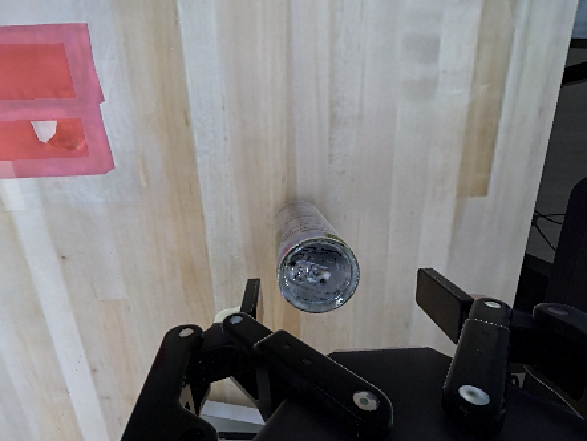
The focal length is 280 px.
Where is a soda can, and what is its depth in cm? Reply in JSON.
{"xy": [330, 272], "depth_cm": 17.4}
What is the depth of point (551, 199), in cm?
105.7
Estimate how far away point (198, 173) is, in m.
0.286
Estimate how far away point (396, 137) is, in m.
0.280
